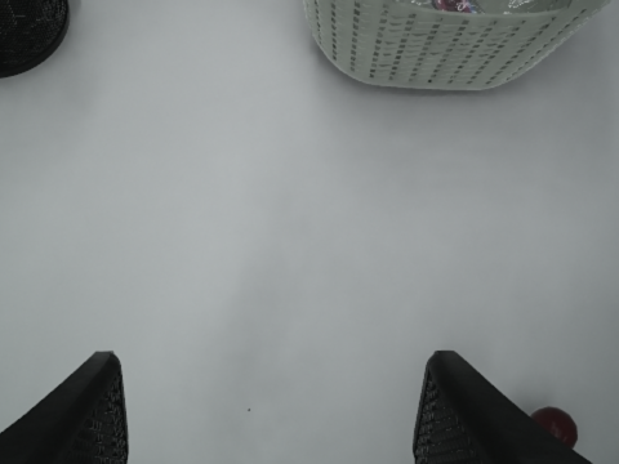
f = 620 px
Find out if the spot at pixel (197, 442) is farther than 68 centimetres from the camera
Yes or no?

No

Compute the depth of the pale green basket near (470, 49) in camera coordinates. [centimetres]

30.4 centimetres

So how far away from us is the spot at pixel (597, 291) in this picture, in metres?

0.329 metres

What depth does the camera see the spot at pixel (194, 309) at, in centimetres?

30.7 centimetres

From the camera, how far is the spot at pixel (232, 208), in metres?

0.327 metres

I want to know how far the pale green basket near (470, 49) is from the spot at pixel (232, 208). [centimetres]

14.2 centimetres

